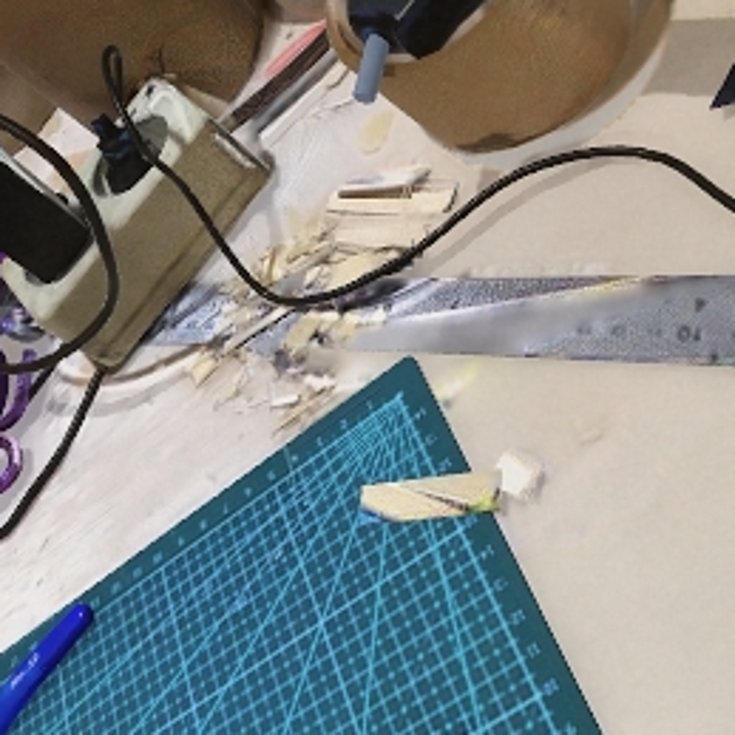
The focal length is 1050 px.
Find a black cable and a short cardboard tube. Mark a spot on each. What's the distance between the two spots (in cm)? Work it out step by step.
Black cable: pixel (100, 322), depth ≈ 37.0 cm
Short cardboard tube: pixel (540, 75), depth ≈ 32.1 cm
Difference in the image plane ≈ 16.4 cm
Depth difference = 37.0 - 32.1 = 4.9 cm
Straight-line distance = √(difference in the image plane² + depth difference²) = √(16.4² + 4.9²) = 17.1 cm
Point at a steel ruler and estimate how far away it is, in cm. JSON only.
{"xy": [489, 319], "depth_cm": 32.2}
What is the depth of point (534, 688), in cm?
26.3
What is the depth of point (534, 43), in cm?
31.2
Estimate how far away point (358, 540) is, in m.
0.314
